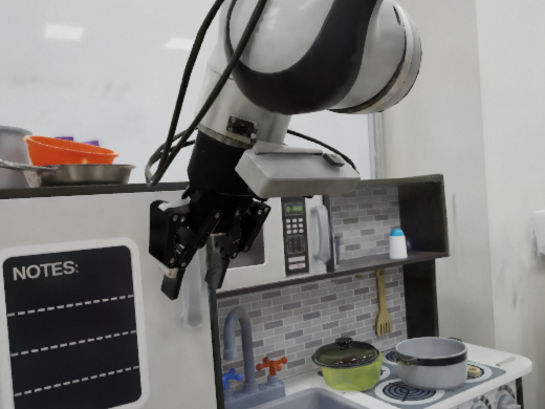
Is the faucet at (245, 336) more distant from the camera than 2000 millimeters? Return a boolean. false
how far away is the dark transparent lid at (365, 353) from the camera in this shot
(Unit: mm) It's roughly 853 millimeters from the lens.
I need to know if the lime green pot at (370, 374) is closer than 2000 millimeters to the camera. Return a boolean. true
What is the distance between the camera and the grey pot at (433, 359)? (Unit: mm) Roughly 815 millimeters.
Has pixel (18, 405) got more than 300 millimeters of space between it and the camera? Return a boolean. true
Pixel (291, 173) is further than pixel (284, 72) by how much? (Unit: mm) Estimated 105 millimeters.
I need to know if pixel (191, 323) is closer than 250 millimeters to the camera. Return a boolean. false
